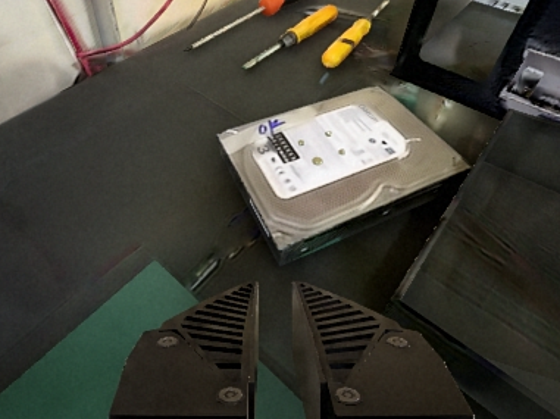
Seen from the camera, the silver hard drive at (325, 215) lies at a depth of 21 cm.
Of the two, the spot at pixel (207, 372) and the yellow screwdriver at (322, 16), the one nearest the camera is the spot at pixel (207, 372).
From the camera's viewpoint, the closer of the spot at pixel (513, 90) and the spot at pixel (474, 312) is the spot at pixel (474, 312).
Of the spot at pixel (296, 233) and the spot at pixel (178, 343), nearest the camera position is the spot at pixel (178, 343).
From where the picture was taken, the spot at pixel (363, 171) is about 23 cm away.
